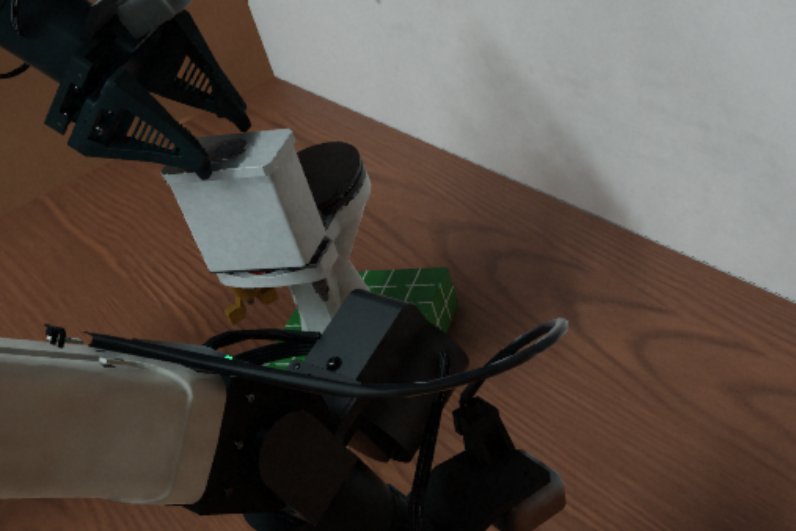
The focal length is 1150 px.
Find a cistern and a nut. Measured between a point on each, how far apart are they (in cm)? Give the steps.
Cistern: pixel (231, 220), depth: about 80.5 cm
Nut: pixel (231, 311), depth: about 87.2 cm
Gap in the image plane: about 6.5 cm
Depth gap = 87.2 - 80.5 = 6.7 cm
Distance = sqrt(gap in the image plane^2 + depth gap^2) = sqrt(6.5^2 + 6.7^2) = 9.3 cm
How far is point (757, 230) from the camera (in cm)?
93.6
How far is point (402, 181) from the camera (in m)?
1.252
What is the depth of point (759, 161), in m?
0.889
